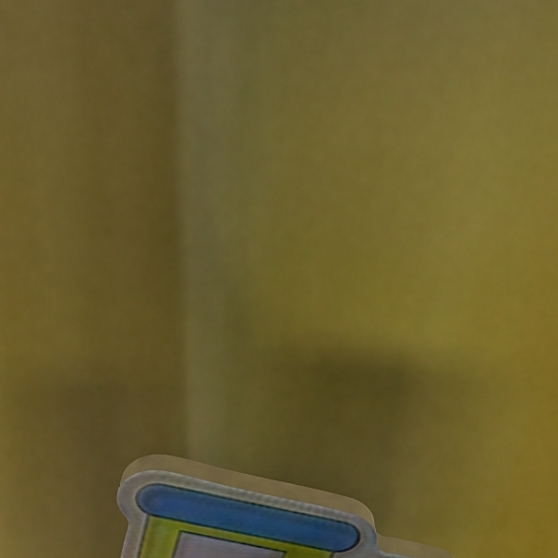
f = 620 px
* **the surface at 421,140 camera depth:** 114 millimetres
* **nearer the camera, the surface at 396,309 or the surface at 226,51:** The surface at 226,51
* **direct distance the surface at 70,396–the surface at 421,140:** 93 millimetres
